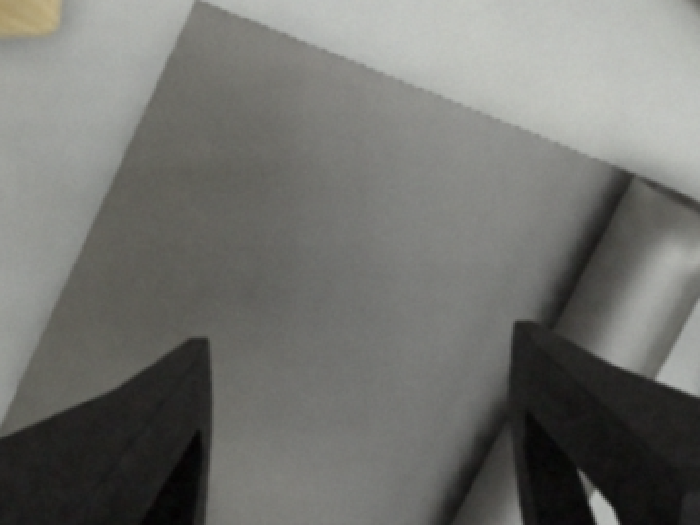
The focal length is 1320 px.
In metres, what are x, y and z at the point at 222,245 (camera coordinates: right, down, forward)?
(-0.028, -0.004, 0.292)

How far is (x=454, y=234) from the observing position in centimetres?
29.6

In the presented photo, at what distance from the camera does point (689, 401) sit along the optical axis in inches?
5.42

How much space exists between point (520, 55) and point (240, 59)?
0.201 feet

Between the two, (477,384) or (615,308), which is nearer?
(615,308)

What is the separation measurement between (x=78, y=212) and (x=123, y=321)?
27 millimetres

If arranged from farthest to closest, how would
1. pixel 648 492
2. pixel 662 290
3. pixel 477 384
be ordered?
pixel 477 384 → pixel 662 290 → pixel 648 492

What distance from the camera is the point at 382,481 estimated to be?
31.4 cm

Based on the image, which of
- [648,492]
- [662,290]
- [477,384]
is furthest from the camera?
[477,384]

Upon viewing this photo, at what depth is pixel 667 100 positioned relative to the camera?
293mm

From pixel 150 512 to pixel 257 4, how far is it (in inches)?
5.36

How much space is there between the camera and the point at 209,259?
293 millimetres

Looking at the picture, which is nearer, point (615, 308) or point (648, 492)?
point (648, 492)

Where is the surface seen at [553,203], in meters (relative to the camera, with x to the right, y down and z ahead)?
(0.046, -0.013, 0.296)

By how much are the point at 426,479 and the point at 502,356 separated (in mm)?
35

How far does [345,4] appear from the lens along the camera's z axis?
28.0 cm

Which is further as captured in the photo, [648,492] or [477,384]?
[477,384]

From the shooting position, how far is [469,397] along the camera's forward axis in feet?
1.014

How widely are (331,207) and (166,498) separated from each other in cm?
12.6

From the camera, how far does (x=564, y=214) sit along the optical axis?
297mm

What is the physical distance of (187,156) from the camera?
0.285 m

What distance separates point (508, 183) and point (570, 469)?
12.7cm

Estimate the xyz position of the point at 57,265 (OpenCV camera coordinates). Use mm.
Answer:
(-65, 1, 292)
